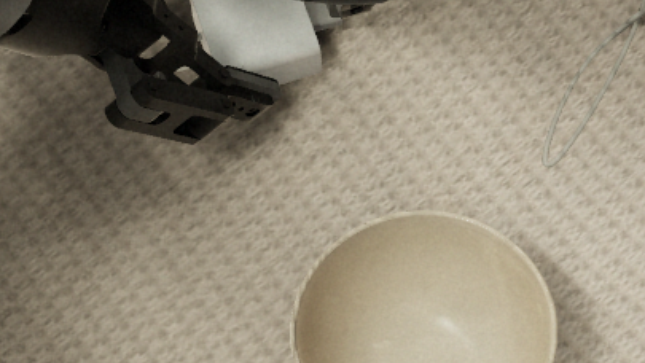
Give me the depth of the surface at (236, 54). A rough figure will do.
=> approximately 1.6 meters
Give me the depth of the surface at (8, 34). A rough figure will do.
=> approximately 1.5 meters
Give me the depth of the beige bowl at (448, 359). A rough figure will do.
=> approximately 1.5 meters
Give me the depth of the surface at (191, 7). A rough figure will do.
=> approximately 1.6 meters
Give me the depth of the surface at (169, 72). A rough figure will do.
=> approximately 1.5 meters
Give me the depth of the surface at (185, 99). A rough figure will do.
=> approximately 1.5 meters
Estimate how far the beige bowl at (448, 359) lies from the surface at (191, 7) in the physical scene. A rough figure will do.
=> approximately 0.2 meters
